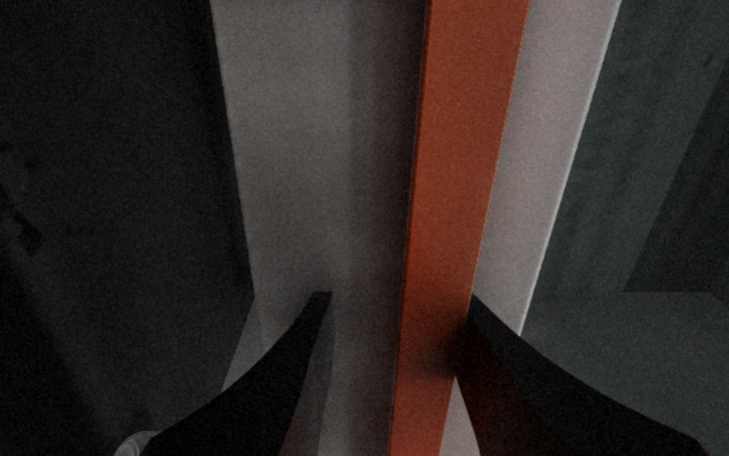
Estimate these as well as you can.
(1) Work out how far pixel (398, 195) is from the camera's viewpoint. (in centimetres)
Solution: 11.3 centimetres
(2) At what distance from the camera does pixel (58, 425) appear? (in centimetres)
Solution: 34.0 centimetres
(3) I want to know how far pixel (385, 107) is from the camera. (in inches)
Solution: 3.9 inches
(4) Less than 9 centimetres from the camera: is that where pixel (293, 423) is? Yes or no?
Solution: Yes
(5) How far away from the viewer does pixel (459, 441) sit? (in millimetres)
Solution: 174 millimetres
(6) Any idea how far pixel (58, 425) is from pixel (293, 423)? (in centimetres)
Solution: 41.0 centimetres
